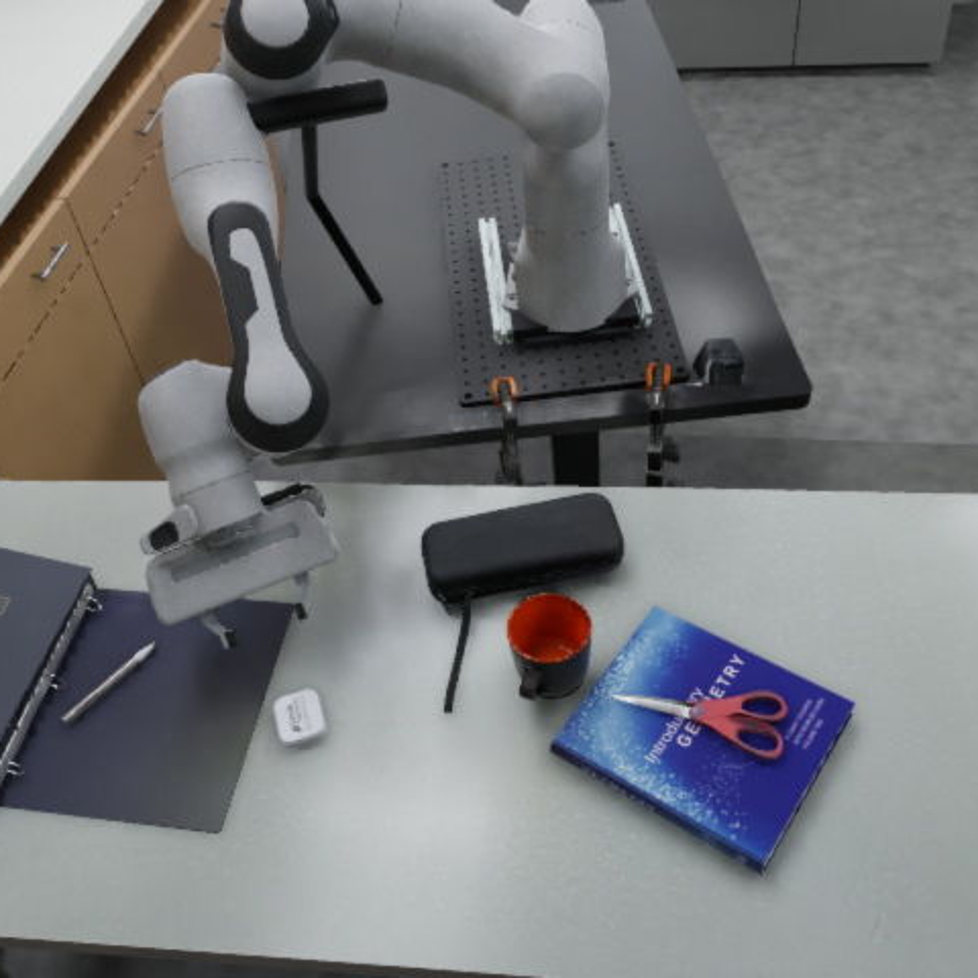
Q1. Is the black mug at [561, 648]'s width under 5 centimetres?
A1. no

Q2. What's the z-distance of the red handled scissors from the camera?
A2. about 111.5 centimetres

